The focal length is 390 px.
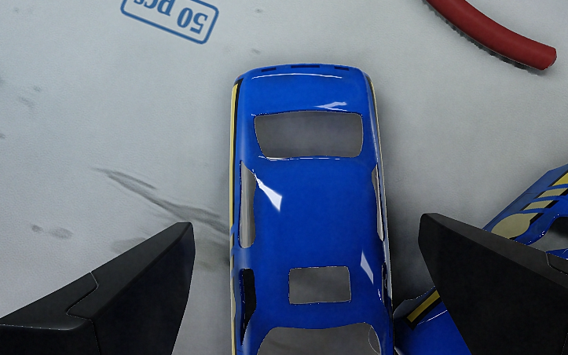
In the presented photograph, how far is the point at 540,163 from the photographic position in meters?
0.144

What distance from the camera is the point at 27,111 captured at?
140 millimetres

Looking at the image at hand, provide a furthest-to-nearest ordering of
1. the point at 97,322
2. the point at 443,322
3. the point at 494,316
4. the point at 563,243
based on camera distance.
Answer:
the point at 563,243
the point at 443,322
the point at 494,316
the point at 97,322

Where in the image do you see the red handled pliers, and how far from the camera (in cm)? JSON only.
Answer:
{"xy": [448, 1], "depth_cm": 13.9}

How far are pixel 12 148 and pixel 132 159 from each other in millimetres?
42

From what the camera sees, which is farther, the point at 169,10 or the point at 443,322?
the point at 169,10

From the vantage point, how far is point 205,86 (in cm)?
14.2

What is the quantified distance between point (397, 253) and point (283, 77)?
0.242 feet

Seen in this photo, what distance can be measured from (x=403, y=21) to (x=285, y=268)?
0.341 feet

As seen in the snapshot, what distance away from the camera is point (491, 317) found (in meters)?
0.081

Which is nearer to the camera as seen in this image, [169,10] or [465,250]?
[465,250]

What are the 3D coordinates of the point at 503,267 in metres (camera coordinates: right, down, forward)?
(0.043, 0.018, 0.076)

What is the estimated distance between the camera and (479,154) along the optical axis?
14.3 cm

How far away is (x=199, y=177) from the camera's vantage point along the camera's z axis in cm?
13.9

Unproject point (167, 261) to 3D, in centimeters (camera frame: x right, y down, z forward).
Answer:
(-2.5, 1.8, 8.6)

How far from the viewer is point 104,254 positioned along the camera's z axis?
0.136 m

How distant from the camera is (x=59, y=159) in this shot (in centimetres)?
13.8

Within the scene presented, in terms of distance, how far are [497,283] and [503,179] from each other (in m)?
0.078
